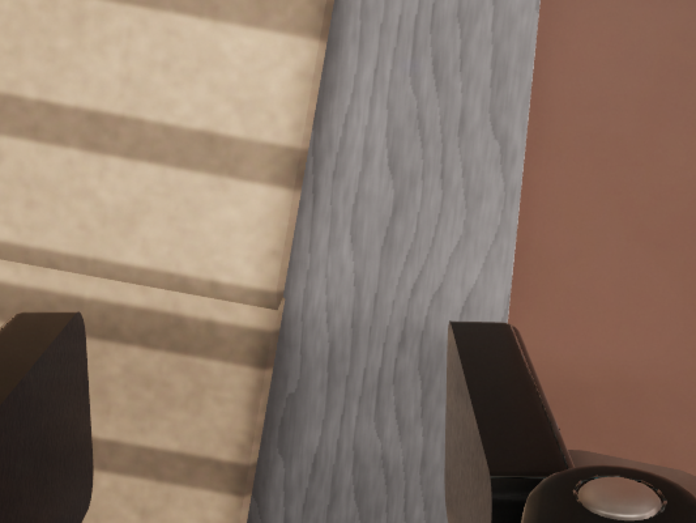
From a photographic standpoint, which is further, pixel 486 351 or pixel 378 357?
pixel 378 357

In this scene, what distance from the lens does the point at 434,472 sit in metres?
0.189

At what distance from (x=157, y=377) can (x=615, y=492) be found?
132 mm

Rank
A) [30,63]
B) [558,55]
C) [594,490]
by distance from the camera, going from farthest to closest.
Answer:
[558,55]
[30,63]
[594,490]

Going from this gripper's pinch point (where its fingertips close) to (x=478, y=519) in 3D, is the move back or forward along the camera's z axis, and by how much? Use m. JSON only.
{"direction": "back", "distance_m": 0.032}

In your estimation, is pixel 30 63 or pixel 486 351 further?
pixel 30 63

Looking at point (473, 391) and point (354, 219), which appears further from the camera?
point (354, 219)

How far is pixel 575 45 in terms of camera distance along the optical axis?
26.2 centimetres

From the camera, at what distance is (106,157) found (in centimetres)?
17.5

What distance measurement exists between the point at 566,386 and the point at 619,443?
23 mm

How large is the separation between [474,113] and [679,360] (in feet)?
0.441

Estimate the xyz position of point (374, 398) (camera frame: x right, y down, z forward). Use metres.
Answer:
(0.005, 0.026, 0.187)

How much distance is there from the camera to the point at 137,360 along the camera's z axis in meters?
0.182

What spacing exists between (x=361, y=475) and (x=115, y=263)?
6.1cm

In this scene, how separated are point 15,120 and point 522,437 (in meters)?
0.127

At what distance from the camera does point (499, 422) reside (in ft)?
0.260

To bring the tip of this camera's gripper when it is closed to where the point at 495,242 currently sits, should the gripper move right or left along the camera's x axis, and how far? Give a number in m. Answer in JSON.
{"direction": "right", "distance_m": 0.035}

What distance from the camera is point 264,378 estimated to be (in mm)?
182

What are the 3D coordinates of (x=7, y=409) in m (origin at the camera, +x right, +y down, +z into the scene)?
(-0.028, 0.012, 0.082)

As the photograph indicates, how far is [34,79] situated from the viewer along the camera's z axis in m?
0.173

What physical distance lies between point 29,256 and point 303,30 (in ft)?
0.210

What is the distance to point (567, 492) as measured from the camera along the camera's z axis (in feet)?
0.206

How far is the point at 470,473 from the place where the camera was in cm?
8.4

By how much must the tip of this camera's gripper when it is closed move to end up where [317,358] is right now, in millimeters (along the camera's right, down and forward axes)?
(2, 1, 75)

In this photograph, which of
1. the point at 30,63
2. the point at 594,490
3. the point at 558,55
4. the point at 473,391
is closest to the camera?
the point at 594,490

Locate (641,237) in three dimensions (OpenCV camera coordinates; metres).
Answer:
(0.080, -0.007, 0.271)

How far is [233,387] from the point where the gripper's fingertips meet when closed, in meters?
0.074
